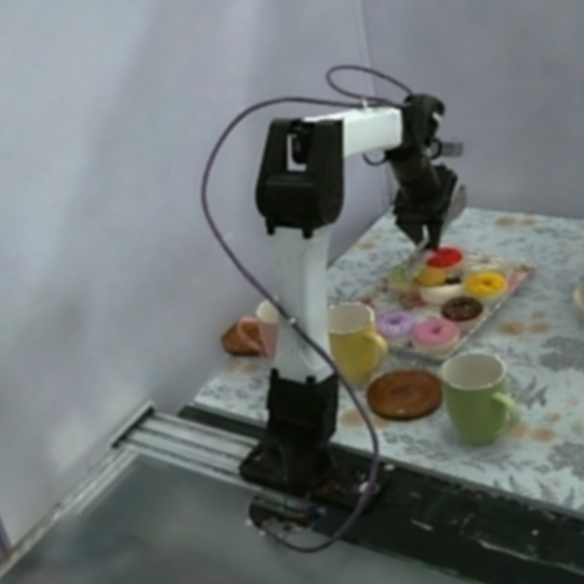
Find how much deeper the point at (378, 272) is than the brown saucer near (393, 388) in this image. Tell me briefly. Roughly 0.3 meters.
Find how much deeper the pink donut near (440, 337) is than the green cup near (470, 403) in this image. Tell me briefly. Roughly 0.2 meters.
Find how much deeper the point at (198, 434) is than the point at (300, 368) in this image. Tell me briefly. Roughly 0.2 meters.
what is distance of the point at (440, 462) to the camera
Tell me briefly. Somewhere near 1.3 meters.
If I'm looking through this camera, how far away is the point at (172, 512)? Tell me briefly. The point at (172, 512) sits about 1.3 meters away.
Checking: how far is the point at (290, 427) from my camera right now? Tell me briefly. Depth: 1.3 meters.
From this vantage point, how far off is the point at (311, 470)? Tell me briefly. Maybe 1.2 meters.
